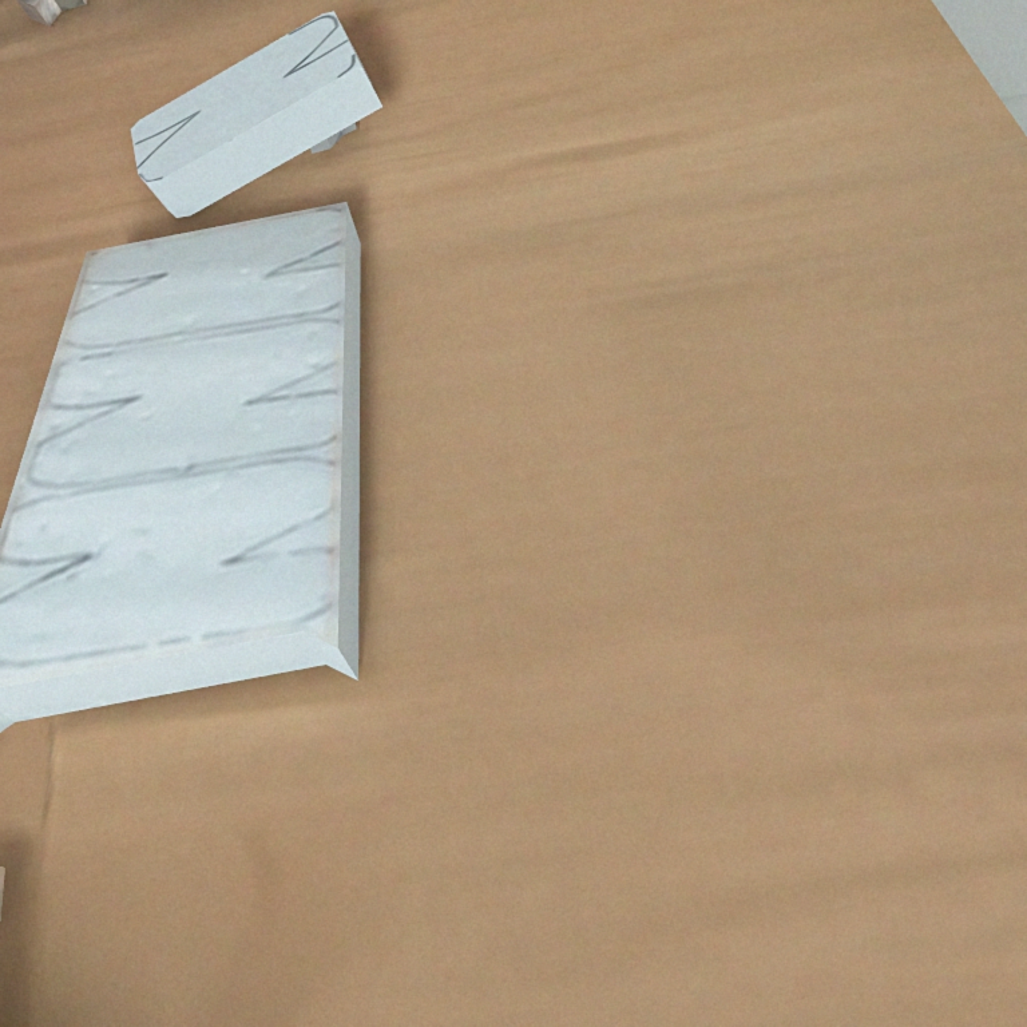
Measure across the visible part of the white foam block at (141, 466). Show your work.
Physical size ≈ 6.7 cm
Endpoints: (20, 466), (359, 468)
Size in pixels = √((359 - 20)² + (468 - 466)²) = 339 px
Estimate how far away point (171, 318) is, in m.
0.203
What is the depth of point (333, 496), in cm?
16.8
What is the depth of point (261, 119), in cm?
23.2
